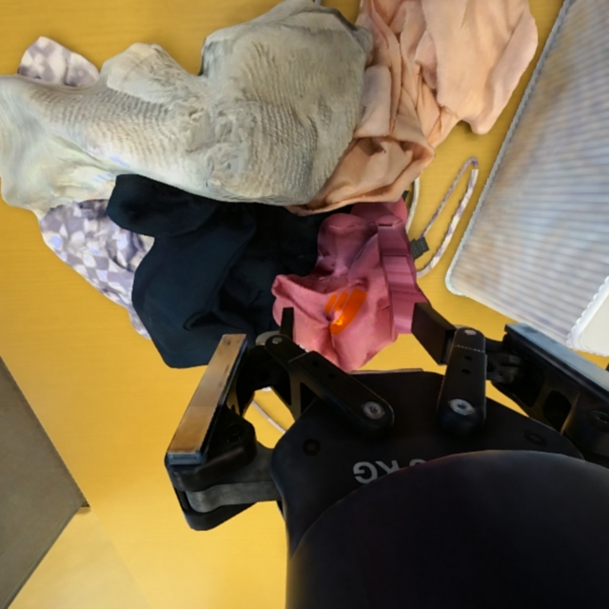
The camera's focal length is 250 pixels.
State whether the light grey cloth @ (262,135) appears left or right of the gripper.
left
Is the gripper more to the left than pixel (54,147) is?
No
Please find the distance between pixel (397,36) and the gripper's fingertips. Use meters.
0.235
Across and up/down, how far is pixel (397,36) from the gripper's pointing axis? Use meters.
0.047 to the right / 0.192 up
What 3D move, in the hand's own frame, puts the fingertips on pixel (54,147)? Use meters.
0.238 to the left / 0.109 up / 0.095 forward
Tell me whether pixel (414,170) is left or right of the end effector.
right
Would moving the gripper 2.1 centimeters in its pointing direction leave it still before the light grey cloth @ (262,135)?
Yes
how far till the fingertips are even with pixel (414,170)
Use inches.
3.6
